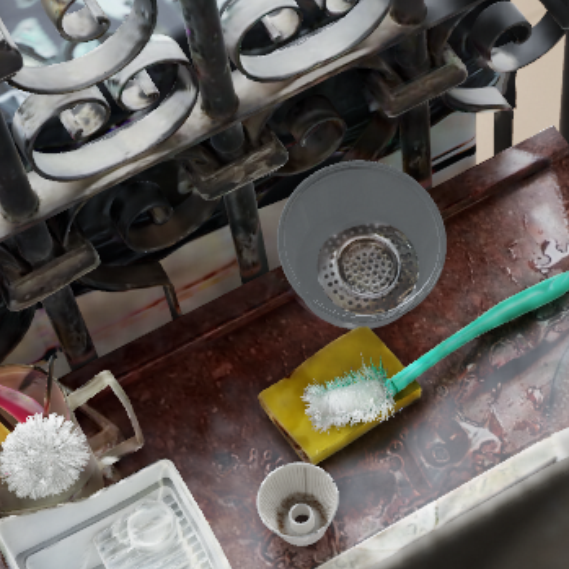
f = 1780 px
What depth would a depth sensor at the camera report for the spot at pixel (x=56, y=558) in feet?
4.4 feet.
At what distance from the camera does the white soap caddy at (x=74, y=563) appear in feet?
4.4 feet.
Guess how far the white plastic filter cup at (x=312, y=499) is from the lens. In feet, please.
4.5 feet.
Measure how far the white soap caddy at (x=74, y=563) and the strainer at (x=359, y=251) are from each other. In feet, please.
1.1 feet.
